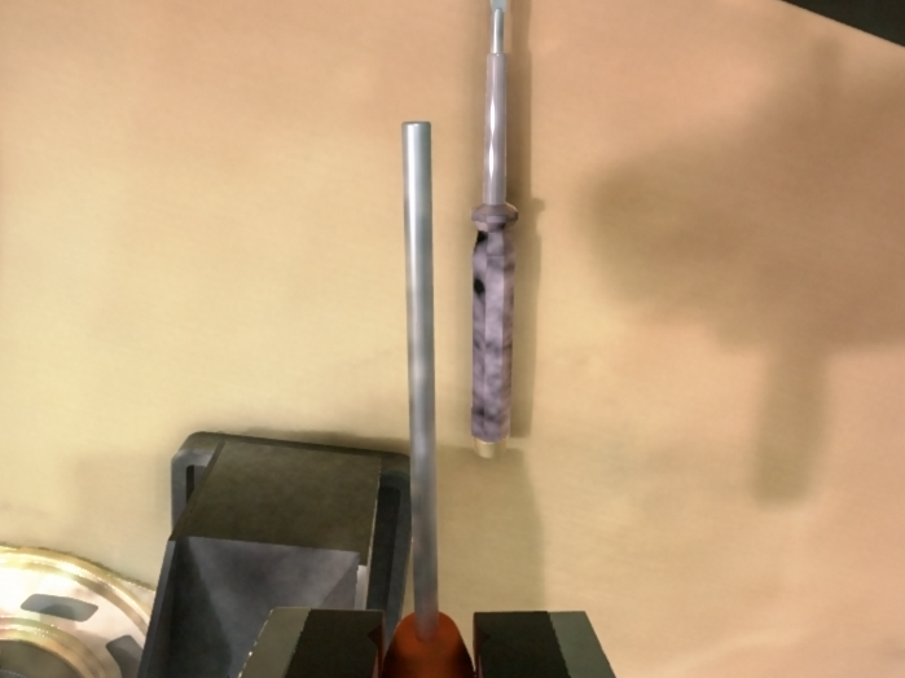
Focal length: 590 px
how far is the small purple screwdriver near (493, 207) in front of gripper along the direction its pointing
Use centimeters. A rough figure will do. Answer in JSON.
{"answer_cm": 7}

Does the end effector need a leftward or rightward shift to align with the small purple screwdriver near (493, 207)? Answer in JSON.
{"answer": "right"}

